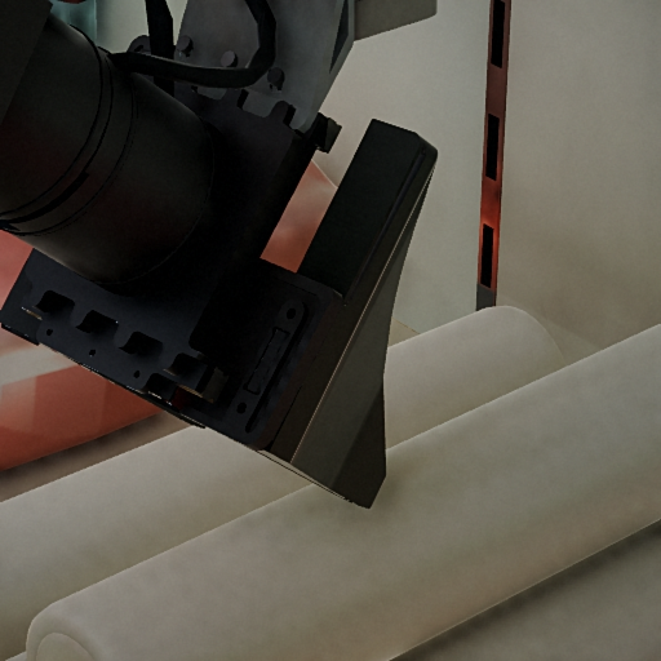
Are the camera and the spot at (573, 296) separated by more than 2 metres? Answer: no
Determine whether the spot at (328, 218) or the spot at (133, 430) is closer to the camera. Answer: the spot at (328, 218)
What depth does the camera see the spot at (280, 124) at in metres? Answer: 0.754 metres
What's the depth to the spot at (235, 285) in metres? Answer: 0.751 metres
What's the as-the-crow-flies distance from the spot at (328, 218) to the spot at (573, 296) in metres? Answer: 0.324 metres
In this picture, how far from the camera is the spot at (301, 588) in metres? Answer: 0.814 metres
